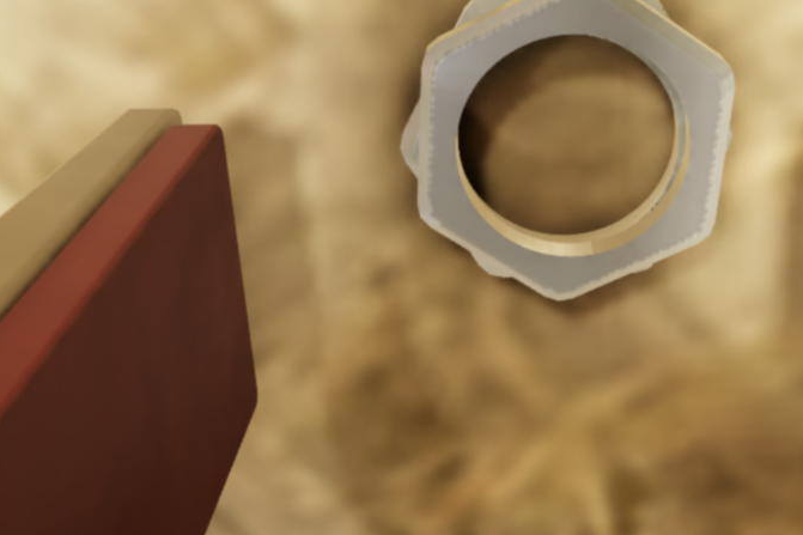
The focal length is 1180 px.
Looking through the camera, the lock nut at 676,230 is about 10 cm away.
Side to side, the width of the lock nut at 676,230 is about 3 cm.
